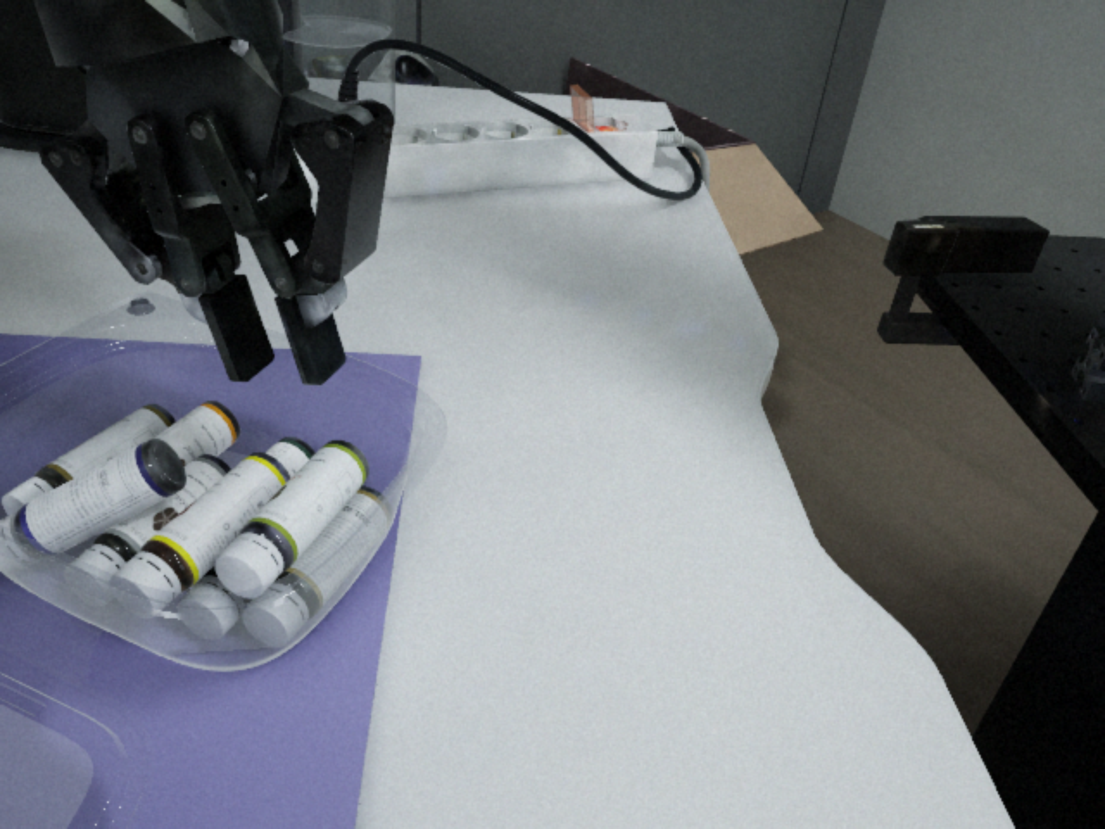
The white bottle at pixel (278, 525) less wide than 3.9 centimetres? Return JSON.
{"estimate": true}

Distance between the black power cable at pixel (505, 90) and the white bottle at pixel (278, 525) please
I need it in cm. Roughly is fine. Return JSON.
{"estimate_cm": 40}

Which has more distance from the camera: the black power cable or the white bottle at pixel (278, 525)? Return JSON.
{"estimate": "black power cable"}

